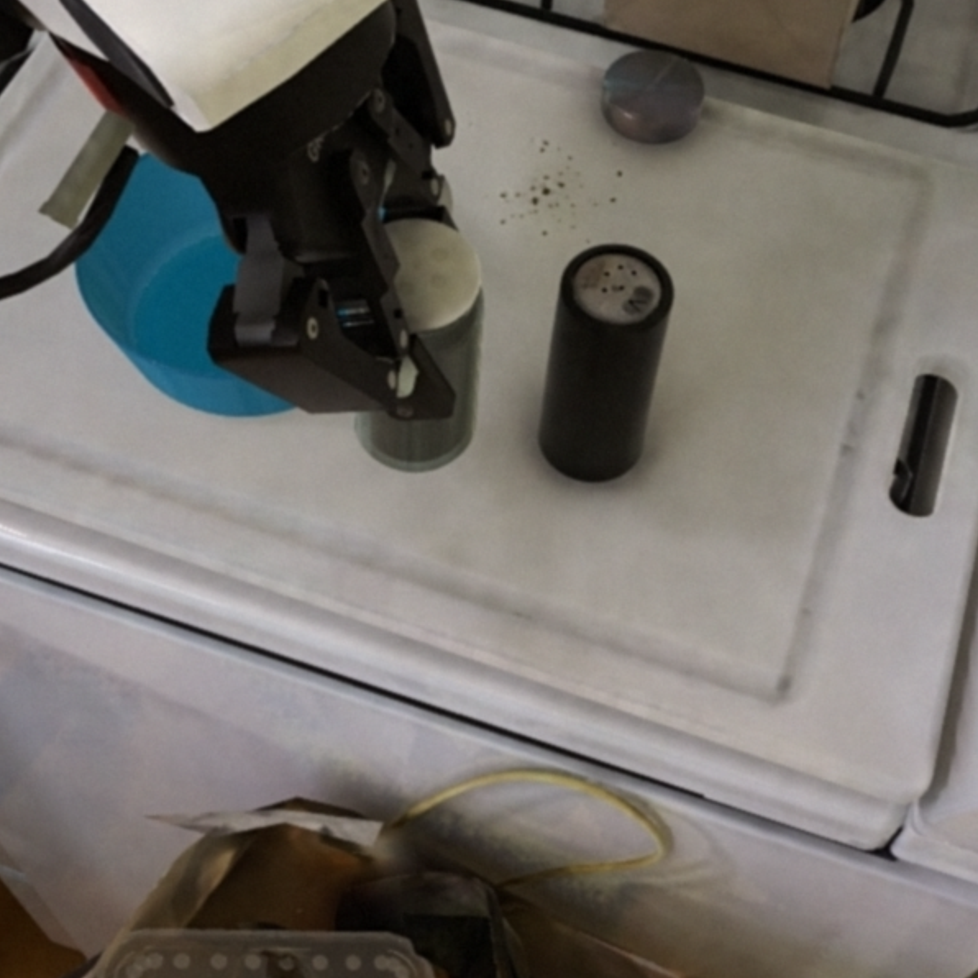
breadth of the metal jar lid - 4.4cm
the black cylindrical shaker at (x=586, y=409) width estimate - 3.9cm
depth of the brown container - 68.7cm
